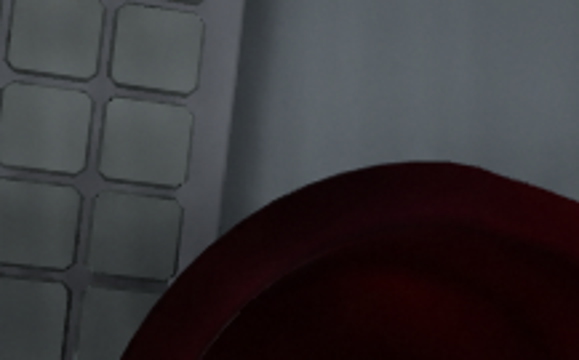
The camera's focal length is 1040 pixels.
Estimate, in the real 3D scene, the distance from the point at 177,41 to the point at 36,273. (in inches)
2.0 inches
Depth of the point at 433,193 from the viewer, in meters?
0.143 meters
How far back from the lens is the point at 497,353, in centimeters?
17.3 centimeters
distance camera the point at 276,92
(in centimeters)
22.2 centimeters
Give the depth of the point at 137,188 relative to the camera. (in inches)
7.8 inches
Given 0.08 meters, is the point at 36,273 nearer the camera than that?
No
